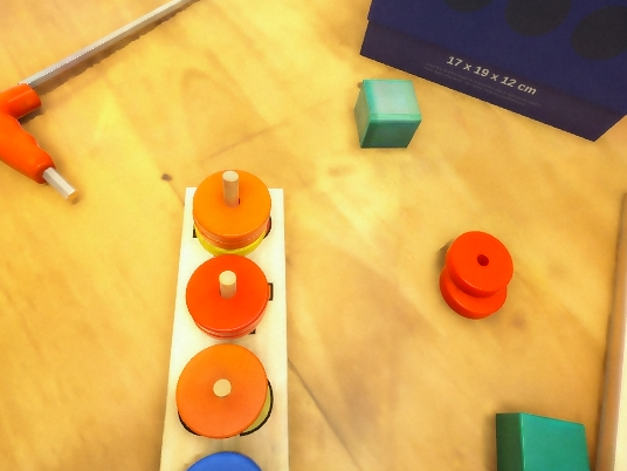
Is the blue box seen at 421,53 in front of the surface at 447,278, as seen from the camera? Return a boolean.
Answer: False
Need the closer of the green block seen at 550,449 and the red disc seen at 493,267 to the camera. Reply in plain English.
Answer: Of the green block seen at 550,449 and the red disc seen at 493,267, the shallower in depth is the green block.
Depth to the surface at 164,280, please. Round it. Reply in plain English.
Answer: The distance from the camera to the surface at 164,280 is 22 centimetres.
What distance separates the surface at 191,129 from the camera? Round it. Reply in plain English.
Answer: The surface at 191,129 sits 26 centimetres from the camera.
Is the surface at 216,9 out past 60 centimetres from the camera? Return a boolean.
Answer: False
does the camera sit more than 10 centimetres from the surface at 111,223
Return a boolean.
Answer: True
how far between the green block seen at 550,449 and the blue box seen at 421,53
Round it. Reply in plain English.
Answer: Measured in 3D, the distance from the green block seen at 550,449 to the blue box seen at 421,53 is 25 centimetres.
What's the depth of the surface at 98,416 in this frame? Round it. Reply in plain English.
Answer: Measured from the camera, the surface at 98,416 is 19 centimetres away.
